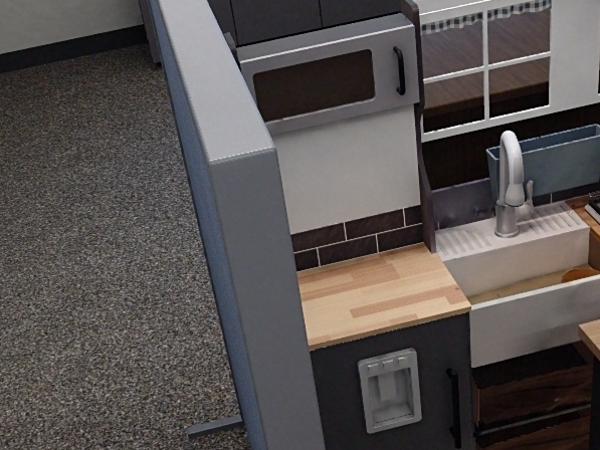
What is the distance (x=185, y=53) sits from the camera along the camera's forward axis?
2.422ft

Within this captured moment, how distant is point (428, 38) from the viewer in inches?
90.12

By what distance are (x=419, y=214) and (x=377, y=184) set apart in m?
0.125

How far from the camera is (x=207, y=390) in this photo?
240.9cm

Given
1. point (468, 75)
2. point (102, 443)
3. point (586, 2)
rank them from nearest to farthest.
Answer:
point (586, 2) < point (468, 75) < point (102, 443)

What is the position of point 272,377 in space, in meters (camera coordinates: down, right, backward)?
(0.112, -0.020, -0.662)

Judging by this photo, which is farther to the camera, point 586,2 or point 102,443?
point 102,443

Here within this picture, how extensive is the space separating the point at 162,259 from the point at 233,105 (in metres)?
2.402

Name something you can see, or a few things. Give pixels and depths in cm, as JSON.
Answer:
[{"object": "microwave door", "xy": [331, 69], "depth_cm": 163.9}, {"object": "tap spout", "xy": [513, 169], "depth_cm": 170.6}]

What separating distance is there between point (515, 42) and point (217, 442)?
1217 mm

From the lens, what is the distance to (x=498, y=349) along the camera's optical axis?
1.787 metres

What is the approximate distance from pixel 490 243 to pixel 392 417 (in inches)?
16.23

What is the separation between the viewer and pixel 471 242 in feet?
6.227

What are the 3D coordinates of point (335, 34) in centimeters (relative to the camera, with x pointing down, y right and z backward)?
(-34.5, 6.4, -164.5)

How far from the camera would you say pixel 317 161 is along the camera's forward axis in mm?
1768

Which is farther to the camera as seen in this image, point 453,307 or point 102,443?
point 102,443

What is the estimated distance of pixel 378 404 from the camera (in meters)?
1.844

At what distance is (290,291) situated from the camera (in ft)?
2.061
